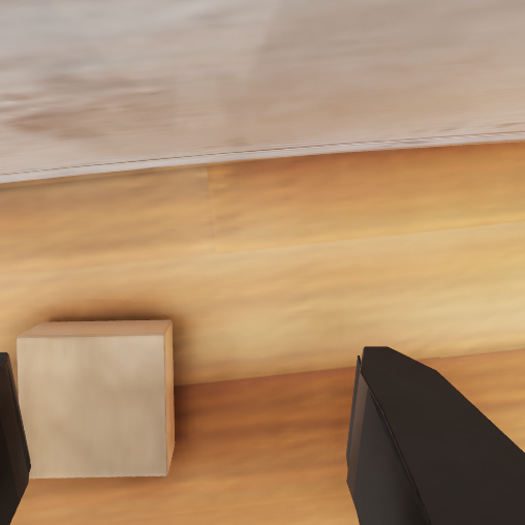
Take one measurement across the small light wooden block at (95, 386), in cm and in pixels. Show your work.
Actual size: about 3.1 cm
Edge pixels: (94, 321), (97, 477)
Apparent size = sqrt((97 - 94)^2 + (477 - 321)^2) = 156 px
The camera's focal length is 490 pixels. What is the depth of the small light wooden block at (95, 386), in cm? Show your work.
Distance from the camera = focal length * actual size / apparent size = 490 * 3.1 / 156 = 9.7 cm
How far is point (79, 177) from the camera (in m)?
0.111
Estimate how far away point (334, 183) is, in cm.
11.1
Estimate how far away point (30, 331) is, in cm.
10.2
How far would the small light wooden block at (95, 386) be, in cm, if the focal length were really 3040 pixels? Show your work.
Distance from the camera = focal length * actual size / apparent size = 3040 * 3.1 / 156 = 60.4 cm
